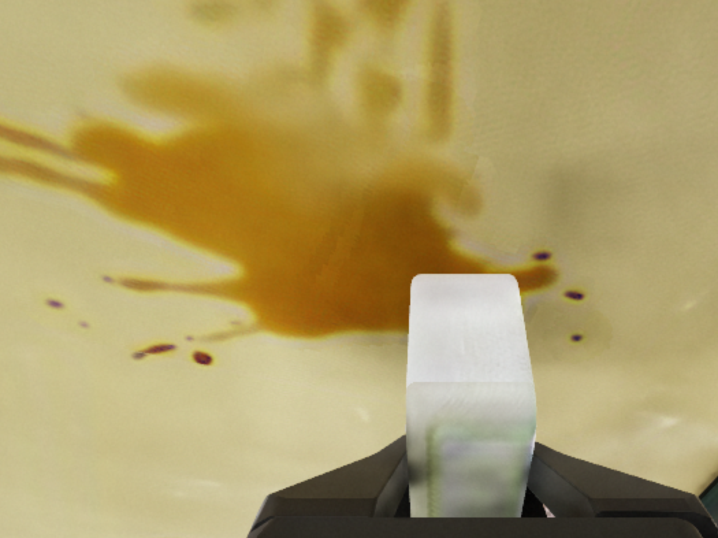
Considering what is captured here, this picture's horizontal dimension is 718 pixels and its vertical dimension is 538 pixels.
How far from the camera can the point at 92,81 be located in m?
0.181

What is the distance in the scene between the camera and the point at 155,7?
167 millimetres

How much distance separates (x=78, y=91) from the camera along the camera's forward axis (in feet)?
0.601

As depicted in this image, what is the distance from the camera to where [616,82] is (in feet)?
0.523

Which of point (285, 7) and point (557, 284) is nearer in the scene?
point (285, 7)

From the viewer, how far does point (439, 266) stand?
0.201 m

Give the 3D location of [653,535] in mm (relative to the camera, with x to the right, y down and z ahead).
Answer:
(43, 39, 77)

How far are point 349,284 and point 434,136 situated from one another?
60 millimetres

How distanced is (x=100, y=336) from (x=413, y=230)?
131mm

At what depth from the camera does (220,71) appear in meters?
0.174

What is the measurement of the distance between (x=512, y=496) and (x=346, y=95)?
0.114m

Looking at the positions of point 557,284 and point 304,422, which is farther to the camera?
point 304,422

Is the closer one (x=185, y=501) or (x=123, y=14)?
(x=123, y=14)

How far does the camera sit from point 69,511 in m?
0.327

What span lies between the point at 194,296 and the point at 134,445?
0.105 meters

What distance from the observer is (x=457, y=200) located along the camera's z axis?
0.609 ft

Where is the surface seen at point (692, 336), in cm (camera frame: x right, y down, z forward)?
(12.4, 2.5, 20.4)
